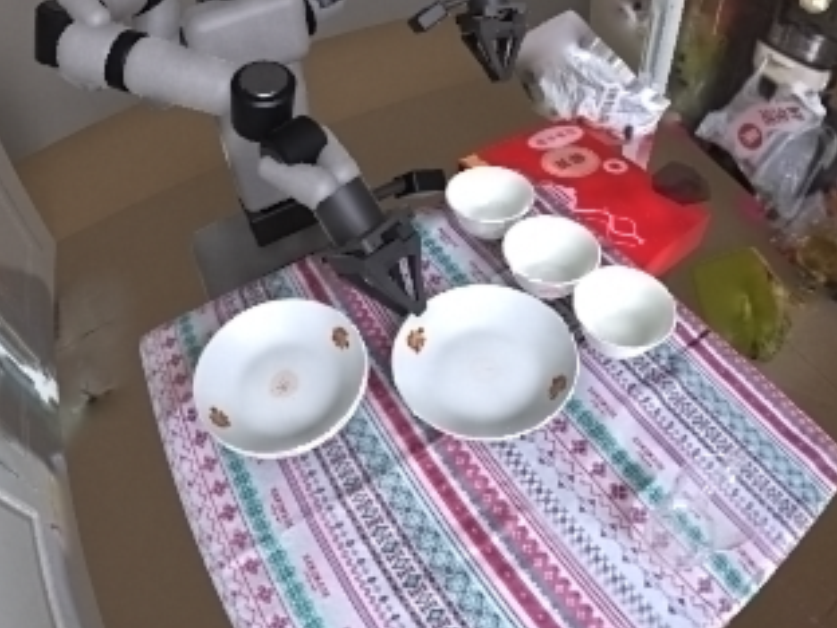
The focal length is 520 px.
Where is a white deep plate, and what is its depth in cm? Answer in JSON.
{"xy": [446, 363], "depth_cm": 51.2}
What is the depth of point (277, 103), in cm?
43.1
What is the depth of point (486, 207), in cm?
67.3
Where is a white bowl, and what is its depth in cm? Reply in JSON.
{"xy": [626, 307], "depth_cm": 55.5}
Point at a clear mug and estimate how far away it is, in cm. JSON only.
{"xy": [706, 516], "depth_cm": 39.0}
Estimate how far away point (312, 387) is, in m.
0.481
